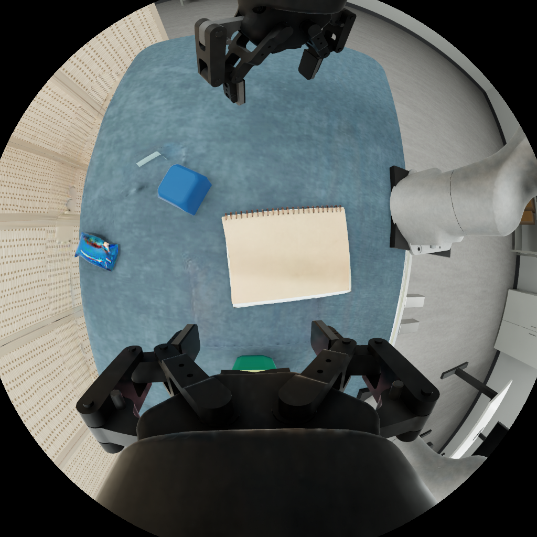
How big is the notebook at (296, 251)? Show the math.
Actual size ≈ 20.8 cm
Opposite edges: (227, 260), (348, 246)
Size in pixels = √((348 - 227)² + (260 - 246)²) = 122 px
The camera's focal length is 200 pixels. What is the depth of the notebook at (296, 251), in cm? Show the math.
Distance = focal length × actual size / size in pixels = 200 × 20.8 / 122 = 34.1 cm
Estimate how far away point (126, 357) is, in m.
0.077
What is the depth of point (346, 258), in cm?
33.1
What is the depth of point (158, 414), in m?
0.047
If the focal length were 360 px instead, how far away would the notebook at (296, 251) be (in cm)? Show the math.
Distance = focal length × actual size / size in pixels = 360 × 20.8 / 122 = 61.4 cm
